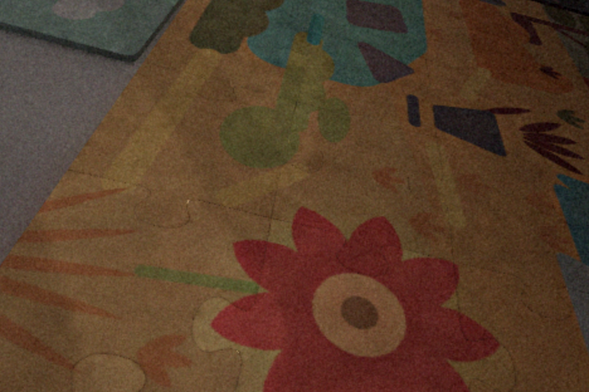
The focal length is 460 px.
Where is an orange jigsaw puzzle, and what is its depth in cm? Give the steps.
Pixel: (497, 48)
Edge pixels: (399, 27), (543, 65)
Apparent span = sqrt((543 - 399)^2 + (65 - 27)^2) = 149 px
True span: about 6.4 cm
Depth = focal length * true span / apparent span = 460 * 6.4 / 149 = 19.8 cm
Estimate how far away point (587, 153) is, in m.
0.154
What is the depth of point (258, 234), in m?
0.103
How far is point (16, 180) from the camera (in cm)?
10.4
